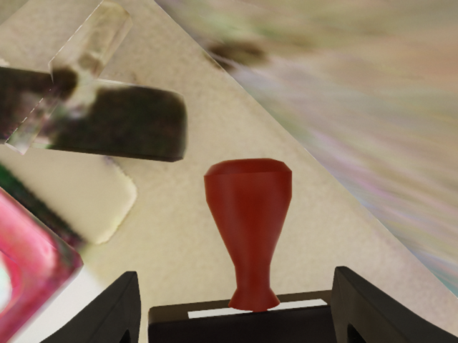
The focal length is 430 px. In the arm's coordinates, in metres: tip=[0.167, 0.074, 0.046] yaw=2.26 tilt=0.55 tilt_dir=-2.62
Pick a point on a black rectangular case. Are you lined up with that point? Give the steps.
Black rectangular case: pixel (110, 121)
Where the gripper would land: (217, 261)
Error right in the picture ≈ -0.038 m
Error up in the picture ≈ 0.052 m
Picture right, in the arm's axes = (cos(yaw), sin(yaw)) = (cos(2.26), sin(2.26)) = (-0.636, 0.772)
Picture up, in the arm's axes = (-sin(yaw), cos(yaw)) = (-0.772, -0.636)
Move = error right × picture right + error up × picture up = -0.038 × (-0.636, 0.772) + 0.052 × (-0.772, -0.636) = (-0.016, -0.062) m
Goal = tip + move = (0.167, 0.074) + (-0.016, -0.062) = (0.151, 0.012) m
Distance to move = √((-0.016)² + (-0.062)²) = 0.064 m
Lined up (within 0.02 m)? 0.064 ≥ 0.02, so no
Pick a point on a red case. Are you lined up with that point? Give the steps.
Red case: pixel (37, 256)
Where the gripper would land: (217, 261)
Error right in the picture ≈ -0.061 m
Error up in the picture ≈ 0.006 m
Picture right, in the arm's axes = (cos(yaw), sin(yaw)) = (cos(2.26), sin(2.26)) = (-0.636, 0.772)
Picture up, in the arm's axes = (-sin(yaw), cos(yaw)) = (-0.772, -0.636)
Move = error right × picture right + error up × picture up = -0.061 × (-0.636, 0.772) + 0.006 × (-0.772, -0.636) = (0.034, -0.051) m
Goal = tip + move = (0.167, 0.074) + (0.034, -0.051) = (0.201, 0.023) m
Distance to move = √(0.034² + (-0.051)²) = 0.061 m
Lined up (within 0.02 m)? 0.061 ≥ 0.02, so no
